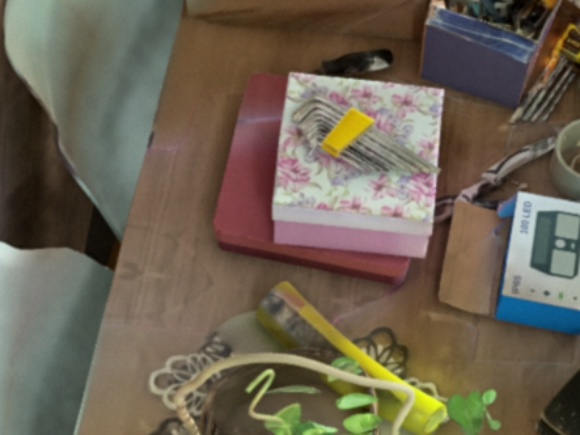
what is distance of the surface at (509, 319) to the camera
approx. 1.95 metres
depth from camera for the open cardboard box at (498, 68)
approx. 2.05 metres
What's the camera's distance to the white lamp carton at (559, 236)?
approx. 1.94 metres
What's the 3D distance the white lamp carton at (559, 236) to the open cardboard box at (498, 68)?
approx. 0.23 metres
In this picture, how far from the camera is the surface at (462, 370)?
approx. 1.93 metres
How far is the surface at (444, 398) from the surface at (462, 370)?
approx. 0.04 metres
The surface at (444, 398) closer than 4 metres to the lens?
yes
